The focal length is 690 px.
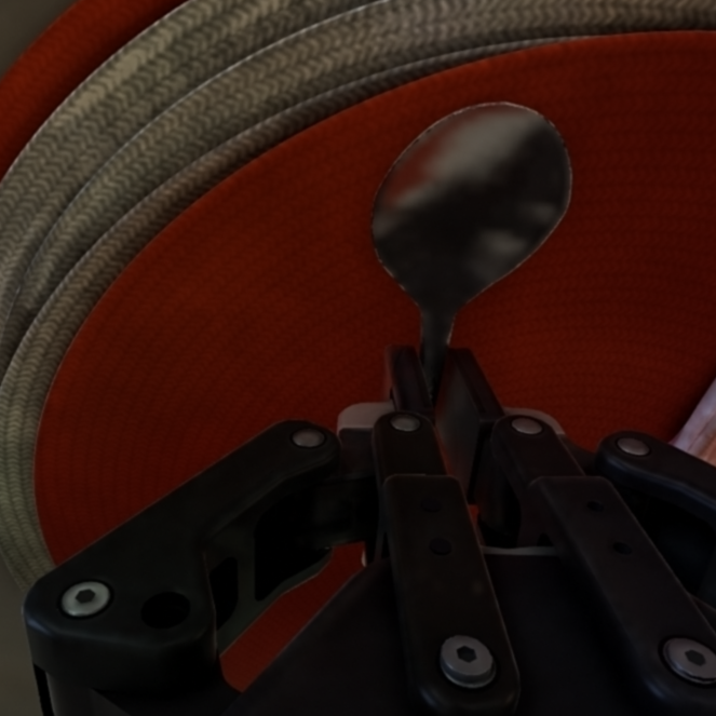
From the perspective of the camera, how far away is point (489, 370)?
22.1 cm

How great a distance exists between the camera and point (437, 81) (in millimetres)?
157

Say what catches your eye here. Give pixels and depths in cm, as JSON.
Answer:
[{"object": "silver spoon", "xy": [480, 207], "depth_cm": 14.0}]

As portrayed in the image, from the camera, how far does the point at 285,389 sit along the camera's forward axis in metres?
0.22

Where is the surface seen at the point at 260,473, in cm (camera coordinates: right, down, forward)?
(-1.6, 1.9, 11.1)

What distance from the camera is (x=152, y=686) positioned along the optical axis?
0.08 metres

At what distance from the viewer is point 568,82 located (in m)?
0.16

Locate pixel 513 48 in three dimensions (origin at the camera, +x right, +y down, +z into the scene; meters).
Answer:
(0.035, -0.070, 0.158)

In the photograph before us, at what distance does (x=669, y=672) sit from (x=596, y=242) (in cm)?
13.9

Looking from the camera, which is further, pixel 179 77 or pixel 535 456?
pixel 179 77

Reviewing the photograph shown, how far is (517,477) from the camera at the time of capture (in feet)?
0.38

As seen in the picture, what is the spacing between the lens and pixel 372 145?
16.7cm

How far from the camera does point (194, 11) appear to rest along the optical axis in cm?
15.7

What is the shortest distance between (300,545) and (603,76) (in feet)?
0.41

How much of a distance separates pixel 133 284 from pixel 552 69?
0.12 meters

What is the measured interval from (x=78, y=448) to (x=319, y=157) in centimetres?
12.9

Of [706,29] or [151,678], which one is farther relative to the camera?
[706,29]

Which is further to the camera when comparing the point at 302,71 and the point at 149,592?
the point at 302,71
